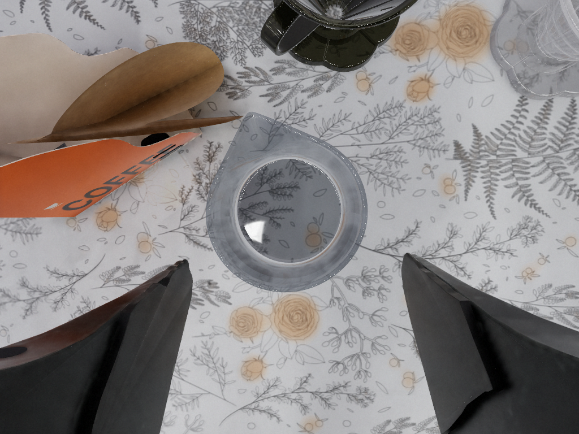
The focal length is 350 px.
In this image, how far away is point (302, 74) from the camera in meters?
0.283

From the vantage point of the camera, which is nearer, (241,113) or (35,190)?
(35,190)

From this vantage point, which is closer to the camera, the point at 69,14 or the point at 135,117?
the point at 135,117

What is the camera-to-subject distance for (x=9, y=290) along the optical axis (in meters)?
0.293

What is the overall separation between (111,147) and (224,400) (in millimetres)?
219

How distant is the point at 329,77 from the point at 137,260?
0.708 feet

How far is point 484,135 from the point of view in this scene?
0.283 meters

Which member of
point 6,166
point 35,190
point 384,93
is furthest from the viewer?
point 384,93

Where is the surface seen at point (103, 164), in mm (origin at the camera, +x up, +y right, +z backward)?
(33, -115, -217)

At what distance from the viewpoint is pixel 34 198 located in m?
0.213

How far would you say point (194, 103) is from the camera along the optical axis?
0.234 meters

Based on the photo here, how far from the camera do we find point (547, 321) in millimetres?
80

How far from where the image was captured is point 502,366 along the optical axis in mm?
79

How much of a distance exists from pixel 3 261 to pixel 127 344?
0.915 feet

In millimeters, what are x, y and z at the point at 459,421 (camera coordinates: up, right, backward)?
(-59, 49, -101)

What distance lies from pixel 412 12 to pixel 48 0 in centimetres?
29.4

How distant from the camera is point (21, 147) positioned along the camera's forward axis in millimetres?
260
